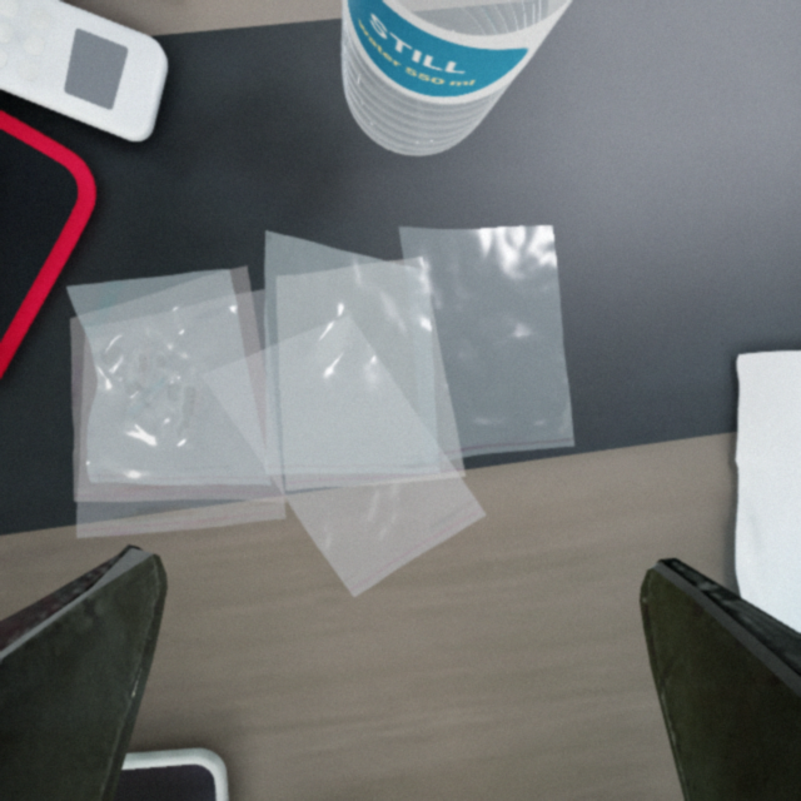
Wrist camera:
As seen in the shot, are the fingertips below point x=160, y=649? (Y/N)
N.
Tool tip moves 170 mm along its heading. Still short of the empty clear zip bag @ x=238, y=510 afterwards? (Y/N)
N.
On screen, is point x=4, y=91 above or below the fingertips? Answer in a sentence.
Point x=4, y=91 appears above the fingertips in the 2D image.
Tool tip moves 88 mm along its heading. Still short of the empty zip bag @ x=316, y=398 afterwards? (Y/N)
Y.
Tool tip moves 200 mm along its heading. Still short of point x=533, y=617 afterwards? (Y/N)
N.
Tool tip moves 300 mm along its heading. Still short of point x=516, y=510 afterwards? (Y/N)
N.
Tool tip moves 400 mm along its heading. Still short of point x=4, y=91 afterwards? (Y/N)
N.
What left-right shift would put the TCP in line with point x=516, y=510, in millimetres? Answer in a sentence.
The arm's lateral step to align the jaws with point x=516, y=510 is 52 mm to the right.
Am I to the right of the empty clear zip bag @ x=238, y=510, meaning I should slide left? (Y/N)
Y.
